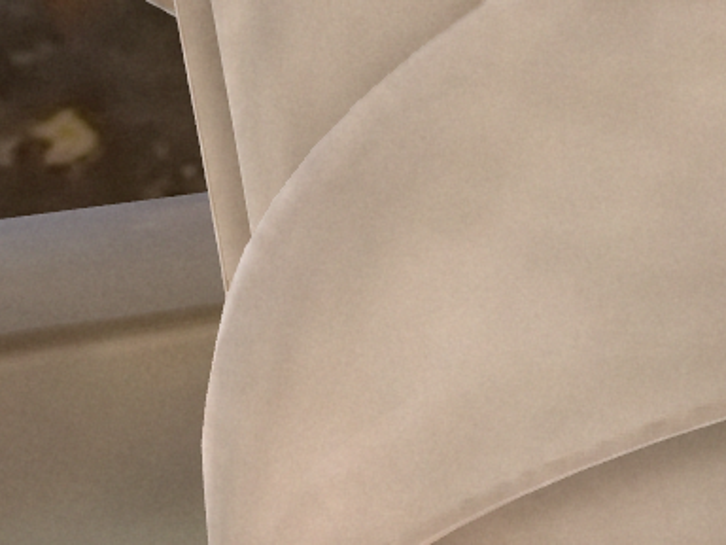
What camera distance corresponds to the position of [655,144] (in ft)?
0.104

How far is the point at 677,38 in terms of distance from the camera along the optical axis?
3.2 cm

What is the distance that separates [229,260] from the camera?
3.03 inches

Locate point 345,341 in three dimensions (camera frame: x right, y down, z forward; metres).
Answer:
(-0.001, 0.003, 0.039)

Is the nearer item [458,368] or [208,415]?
[458,368]

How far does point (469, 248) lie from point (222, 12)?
1.63 inches

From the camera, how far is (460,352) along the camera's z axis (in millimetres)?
34

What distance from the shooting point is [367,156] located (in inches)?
1.59

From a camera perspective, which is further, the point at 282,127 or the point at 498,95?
the point at 282,127

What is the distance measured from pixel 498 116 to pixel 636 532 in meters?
0.016

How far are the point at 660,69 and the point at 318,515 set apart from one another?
0.022 metres

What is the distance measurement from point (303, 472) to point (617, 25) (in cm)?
2.2

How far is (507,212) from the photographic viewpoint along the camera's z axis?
3.4 cm

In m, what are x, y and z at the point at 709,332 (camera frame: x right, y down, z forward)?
(0.011, 0.002, 0.029)

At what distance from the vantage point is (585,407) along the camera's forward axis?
31 mm

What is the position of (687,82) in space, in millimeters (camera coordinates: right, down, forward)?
(11, -6, 32)

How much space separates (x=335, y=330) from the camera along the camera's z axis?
1.58 inches

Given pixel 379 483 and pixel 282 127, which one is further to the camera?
pixel 282 127

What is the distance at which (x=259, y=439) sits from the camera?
0.045 metres
